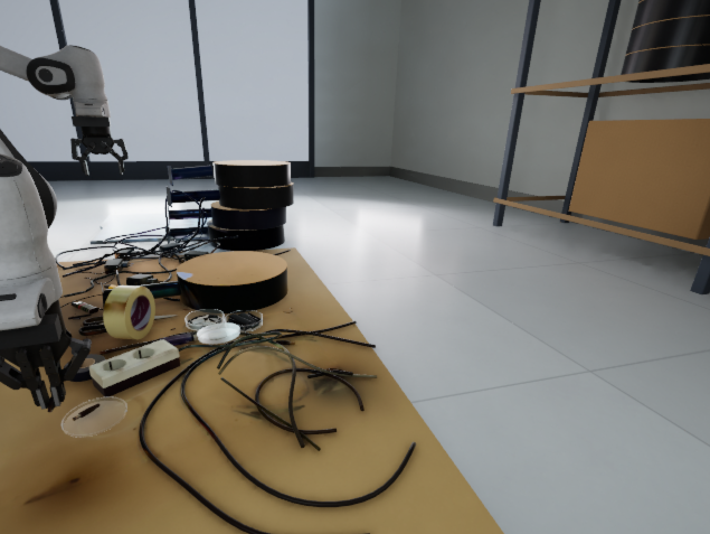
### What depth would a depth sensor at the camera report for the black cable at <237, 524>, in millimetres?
About 452 millimetres.

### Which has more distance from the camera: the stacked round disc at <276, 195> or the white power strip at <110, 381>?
The stacked round disc.

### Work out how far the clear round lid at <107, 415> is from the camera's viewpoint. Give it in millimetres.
About 623 millimetres.

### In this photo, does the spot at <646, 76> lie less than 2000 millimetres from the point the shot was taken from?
Yes.

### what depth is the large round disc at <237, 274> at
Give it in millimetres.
About 1059 millimetres.

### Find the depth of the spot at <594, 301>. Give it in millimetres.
About 1188 millimetres.

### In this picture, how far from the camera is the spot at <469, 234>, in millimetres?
About 1933 millimetres.

